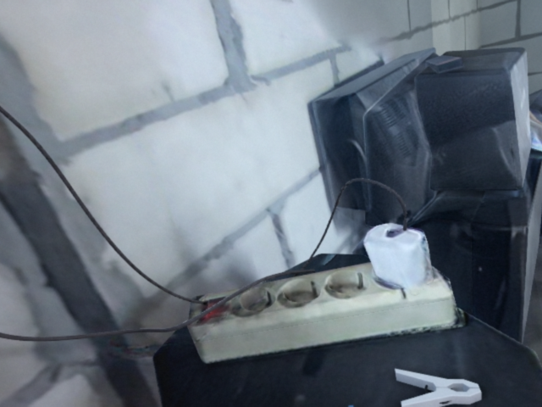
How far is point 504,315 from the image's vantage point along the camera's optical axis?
2.233 feet

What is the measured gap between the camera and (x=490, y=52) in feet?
2.37

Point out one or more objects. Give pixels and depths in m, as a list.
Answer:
- white clothes peg (455,388): 0.238 m
- white charger (403,249): 0.264 m
- cream power strip (229,326): 0.295 m

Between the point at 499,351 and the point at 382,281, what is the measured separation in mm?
96

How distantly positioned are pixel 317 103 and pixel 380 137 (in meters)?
0.15

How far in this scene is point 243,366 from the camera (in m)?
0.30

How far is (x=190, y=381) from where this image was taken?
0.995 feet

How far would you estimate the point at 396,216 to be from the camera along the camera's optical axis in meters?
0.72

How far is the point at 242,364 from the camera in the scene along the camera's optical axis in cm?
30.7

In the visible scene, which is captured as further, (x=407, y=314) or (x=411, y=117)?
(x=411, y=117)

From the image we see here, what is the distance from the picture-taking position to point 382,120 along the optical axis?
26.32 inches

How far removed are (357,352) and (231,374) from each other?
0.12 metres

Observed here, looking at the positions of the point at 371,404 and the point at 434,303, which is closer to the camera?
the point at 371,404

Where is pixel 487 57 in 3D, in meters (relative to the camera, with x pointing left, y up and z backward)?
(-0.441, 0.298, -0.685)

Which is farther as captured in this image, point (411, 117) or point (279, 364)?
point (411, 117)

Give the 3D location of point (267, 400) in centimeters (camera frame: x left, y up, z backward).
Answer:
(0.3, -16.2, -26.7)

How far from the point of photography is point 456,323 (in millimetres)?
277

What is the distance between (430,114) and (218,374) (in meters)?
0.64
